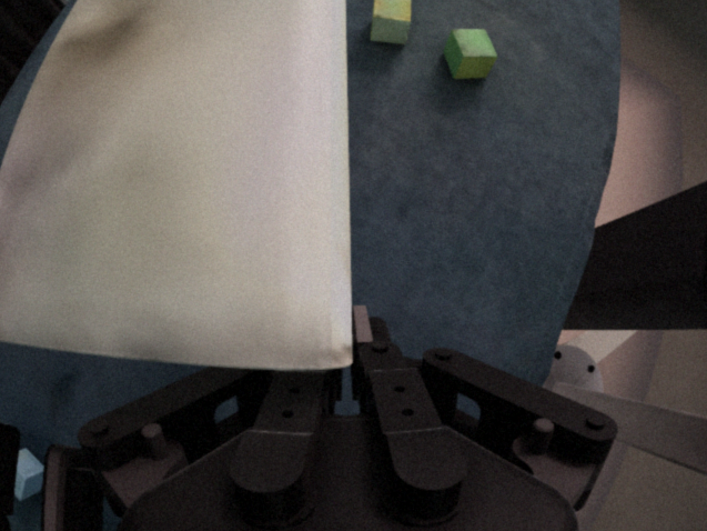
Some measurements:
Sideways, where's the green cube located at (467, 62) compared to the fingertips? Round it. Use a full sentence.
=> The side-to-side move that centers the gripper on the green cube located at (467, 62) is 11 cm right.
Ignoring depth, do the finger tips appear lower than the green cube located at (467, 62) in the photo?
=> Yes.
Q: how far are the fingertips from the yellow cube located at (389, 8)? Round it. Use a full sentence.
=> The distance from the fingertips to the yellow cube located at (389, 8) is 31 cm.
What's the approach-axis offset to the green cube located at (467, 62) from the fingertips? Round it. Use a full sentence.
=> Depth-wise, along the approach, the green cube located at (467, 62) lies in front of the fingers by 20 cm.
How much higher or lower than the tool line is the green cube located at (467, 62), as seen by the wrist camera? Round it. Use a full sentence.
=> Relative to where the jaws point in the wrist view, the green cube located at (467, 62) is 17 cm up.
